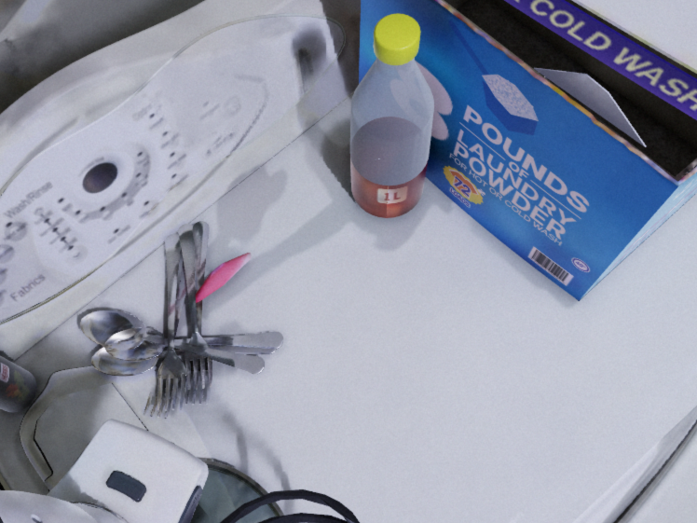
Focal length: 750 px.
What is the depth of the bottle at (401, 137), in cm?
60.9
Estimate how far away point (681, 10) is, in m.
0.430
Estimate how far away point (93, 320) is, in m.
0.707
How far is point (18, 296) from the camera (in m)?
0.689
